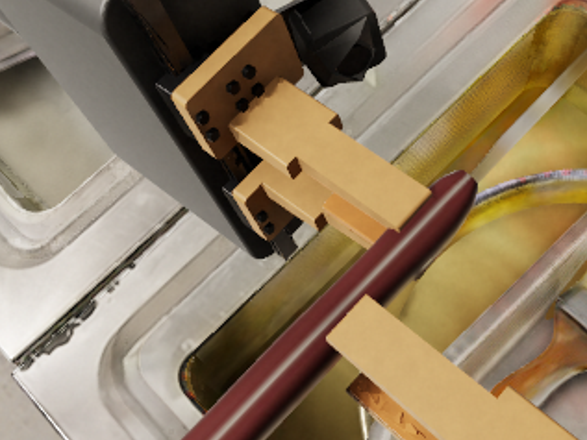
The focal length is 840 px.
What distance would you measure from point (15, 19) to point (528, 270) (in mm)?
472

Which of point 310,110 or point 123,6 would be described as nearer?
point 123,6

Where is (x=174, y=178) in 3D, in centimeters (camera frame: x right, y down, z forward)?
(-4.2, -1.5, 29.5)

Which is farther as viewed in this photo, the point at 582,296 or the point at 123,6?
the point at 582,296

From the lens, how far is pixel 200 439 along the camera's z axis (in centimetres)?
19.8

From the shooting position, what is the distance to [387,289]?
8.25 inches

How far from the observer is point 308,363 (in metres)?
0.202

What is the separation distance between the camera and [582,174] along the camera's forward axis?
0.665m

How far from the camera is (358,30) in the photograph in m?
0.256

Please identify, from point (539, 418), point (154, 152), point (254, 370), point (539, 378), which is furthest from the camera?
point (539, 378)

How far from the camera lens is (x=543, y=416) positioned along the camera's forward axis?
0.169 metres

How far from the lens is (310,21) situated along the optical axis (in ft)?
0.863

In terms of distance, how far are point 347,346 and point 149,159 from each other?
145 mm

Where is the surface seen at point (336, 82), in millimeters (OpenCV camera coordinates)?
(14, -44, 269)

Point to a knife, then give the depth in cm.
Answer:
[234, 413], 19.9 cm

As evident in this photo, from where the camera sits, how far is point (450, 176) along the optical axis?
21.8cm

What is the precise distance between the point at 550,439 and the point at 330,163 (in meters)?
0.091

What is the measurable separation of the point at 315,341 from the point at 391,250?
0.030m
